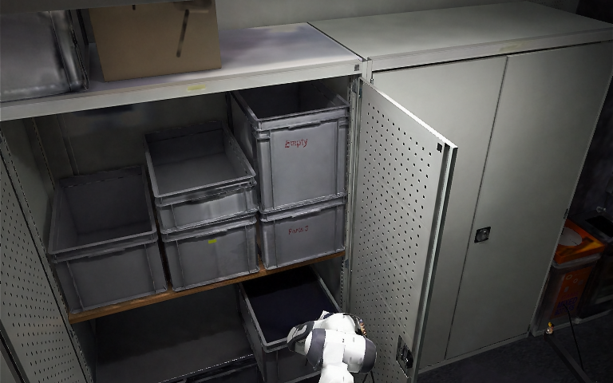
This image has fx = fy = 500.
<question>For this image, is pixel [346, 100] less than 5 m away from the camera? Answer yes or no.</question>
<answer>yes</answer>
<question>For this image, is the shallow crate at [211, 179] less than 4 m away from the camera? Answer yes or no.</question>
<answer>yes</answer>
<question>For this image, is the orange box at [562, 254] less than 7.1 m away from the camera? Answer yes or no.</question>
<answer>yes</answer>
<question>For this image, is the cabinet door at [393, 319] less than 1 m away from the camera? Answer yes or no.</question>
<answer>no</answer>
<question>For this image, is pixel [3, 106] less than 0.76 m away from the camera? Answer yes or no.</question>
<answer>no</answer>
